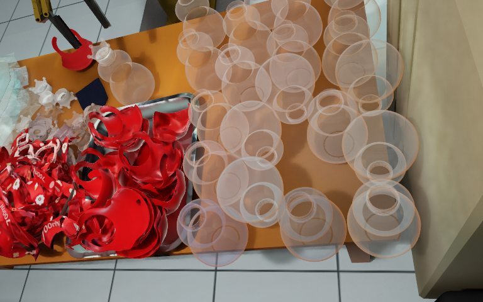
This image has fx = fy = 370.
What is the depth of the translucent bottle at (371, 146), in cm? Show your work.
Physical size ≈ 9.7 cm
Endpoints: (342, 147), (418, 145)
Size in pixels = √((418 − 342)² + (147 − 145)²) = 76 px
Distance from the camera = focal length × physical size / size in pixels = 370 × 9.7 / 76 = 47.2 cm
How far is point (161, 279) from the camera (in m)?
0.970
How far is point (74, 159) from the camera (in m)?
0.761
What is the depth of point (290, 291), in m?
0.854
